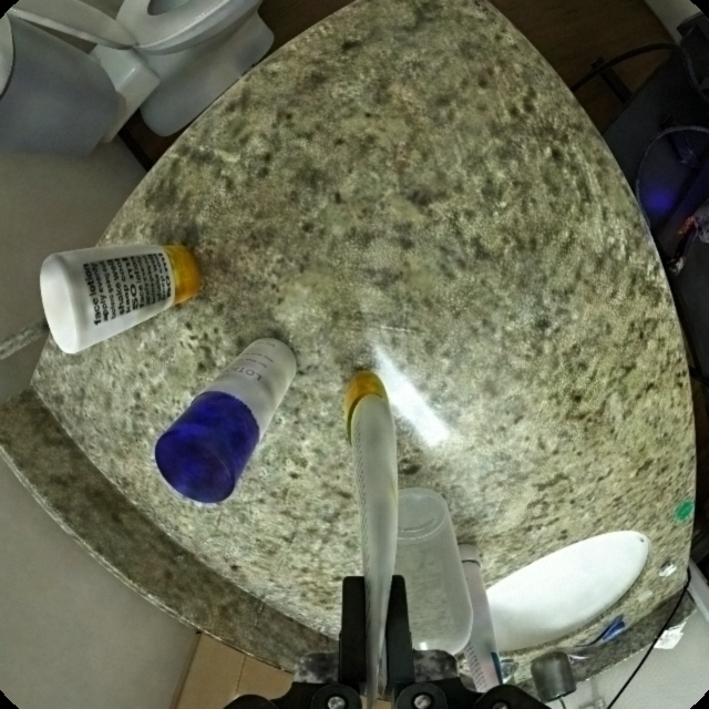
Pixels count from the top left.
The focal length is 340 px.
(1) Tell me how far into the scene the lotion bottle near (x=258, y=368) sits, measured from the camera. [millimetres]
Solution: 173 mm
(2) Tell me how far into the scene the white bottle near (x=109, y=298) sits, measured from the camera. [millimetres]
Solution: 117 mm
(3) Tell me how far into the scene the white tube near (x=383, y=532) sits, measured from the camera. [millimetres]
Solution: 88 mm
